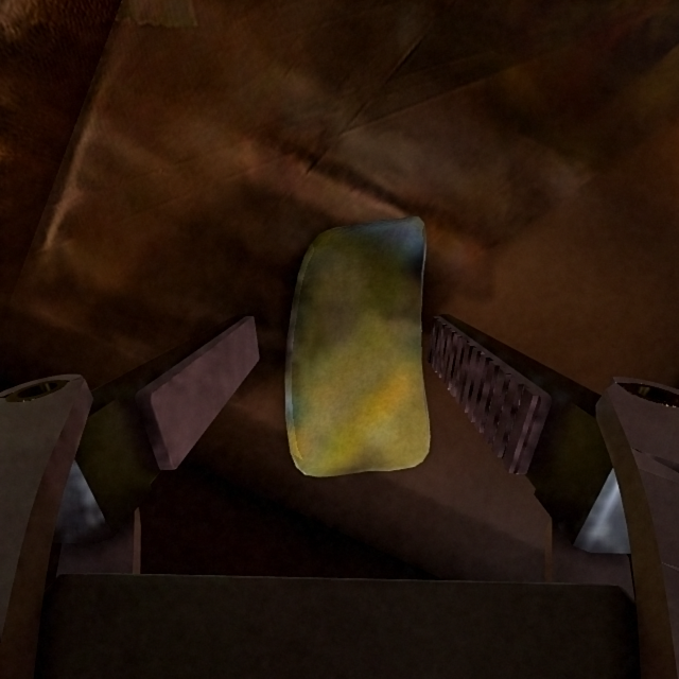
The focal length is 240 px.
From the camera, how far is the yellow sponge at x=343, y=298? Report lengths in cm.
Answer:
9.5 cm
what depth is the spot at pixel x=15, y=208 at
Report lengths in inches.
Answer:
4.4 in
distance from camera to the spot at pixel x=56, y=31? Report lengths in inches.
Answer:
4.0 in
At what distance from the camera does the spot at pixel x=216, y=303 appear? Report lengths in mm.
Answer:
122 mm
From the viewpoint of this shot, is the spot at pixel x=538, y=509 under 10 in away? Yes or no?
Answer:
Yes
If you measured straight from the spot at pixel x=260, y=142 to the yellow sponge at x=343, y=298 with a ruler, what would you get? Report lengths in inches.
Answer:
3.6 in
